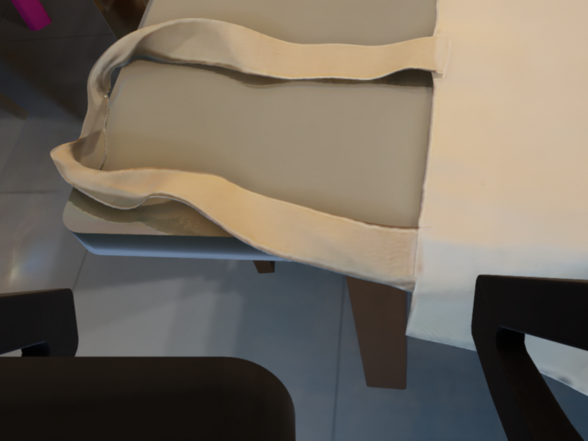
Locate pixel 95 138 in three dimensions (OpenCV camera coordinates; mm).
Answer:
(-108, -44, 311)

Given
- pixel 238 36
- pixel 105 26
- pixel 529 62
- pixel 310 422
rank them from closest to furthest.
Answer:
pixel 529 62 → pixel 238 36 → pixel 310 422 → pixel 105 26

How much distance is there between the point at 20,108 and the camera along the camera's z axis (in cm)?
158.7

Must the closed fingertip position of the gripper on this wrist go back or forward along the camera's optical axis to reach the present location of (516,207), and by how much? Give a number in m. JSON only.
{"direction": "forward", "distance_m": 0.119}

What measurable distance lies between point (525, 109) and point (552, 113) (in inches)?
0.46

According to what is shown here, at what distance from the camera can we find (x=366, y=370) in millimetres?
940

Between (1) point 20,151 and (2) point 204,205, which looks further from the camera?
(1) point 20,151

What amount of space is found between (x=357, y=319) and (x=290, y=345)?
348 mm

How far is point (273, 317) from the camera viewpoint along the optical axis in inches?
44.10

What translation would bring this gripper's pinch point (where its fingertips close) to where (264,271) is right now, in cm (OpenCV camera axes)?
(-5.5, 8.4, 103.9)

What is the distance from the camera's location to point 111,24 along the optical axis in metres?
0.674

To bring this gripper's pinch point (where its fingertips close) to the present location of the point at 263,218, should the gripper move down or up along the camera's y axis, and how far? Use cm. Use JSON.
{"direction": "up", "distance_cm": 2.1}

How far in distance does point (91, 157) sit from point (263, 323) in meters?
0.847

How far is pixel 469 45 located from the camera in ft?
0.986

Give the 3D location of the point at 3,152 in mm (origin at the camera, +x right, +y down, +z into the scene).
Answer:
(-762, -179, 1501)

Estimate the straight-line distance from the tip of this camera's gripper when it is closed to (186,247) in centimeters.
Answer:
15.8

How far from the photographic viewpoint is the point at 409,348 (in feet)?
3.422

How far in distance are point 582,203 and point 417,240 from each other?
71 millimetres

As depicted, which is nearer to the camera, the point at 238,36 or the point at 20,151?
the point at 238,36

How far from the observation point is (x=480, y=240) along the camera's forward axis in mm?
242

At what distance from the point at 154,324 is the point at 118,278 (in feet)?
0.477

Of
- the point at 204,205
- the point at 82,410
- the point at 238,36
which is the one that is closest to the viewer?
the point at 82,410

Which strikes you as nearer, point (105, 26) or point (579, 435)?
point (579, 435)

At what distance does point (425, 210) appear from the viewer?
0.251m

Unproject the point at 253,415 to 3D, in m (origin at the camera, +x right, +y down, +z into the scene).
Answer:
(-0.003, 0.014, 0.042)

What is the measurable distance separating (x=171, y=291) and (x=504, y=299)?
1.127 meters

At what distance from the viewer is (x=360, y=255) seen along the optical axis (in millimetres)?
249
